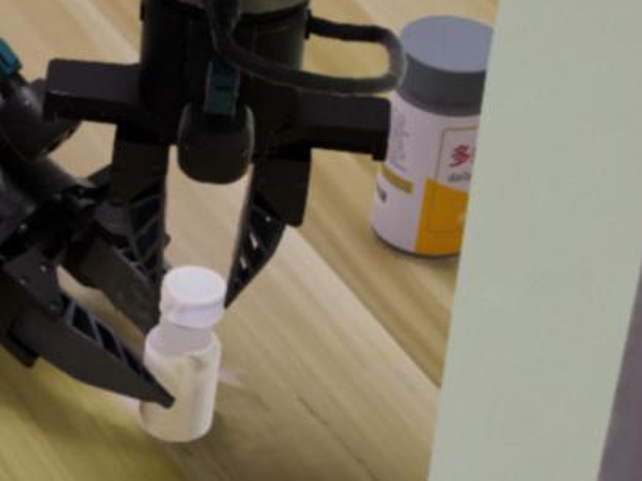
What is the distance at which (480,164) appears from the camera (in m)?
0.854

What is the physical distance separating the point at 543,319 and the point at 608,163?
0.146 feet

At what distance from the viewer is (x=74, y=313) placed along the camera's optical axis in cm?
152.7

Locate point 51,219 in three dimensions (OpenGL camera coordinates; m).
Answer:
(-0.118, 0.009, -1.544)

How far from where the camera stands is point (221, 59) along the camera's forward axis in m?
1.355

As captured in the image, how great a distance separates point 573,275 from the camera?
0.892 metres

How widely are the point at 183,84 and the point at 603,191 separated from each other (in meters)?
0.545

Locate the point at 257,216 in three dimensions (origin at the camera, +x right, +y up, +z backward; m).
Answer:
(-0.026, 0.010, -1.483)

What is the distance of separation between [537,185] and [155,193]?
0.607 metres

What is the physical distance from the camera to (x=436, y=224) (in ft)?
5.470

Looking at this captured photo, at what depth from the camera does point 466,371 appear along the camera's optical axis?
888mm

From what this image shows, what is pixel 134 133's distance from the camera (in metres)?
1.443

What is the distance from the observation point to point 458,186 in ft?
5.439
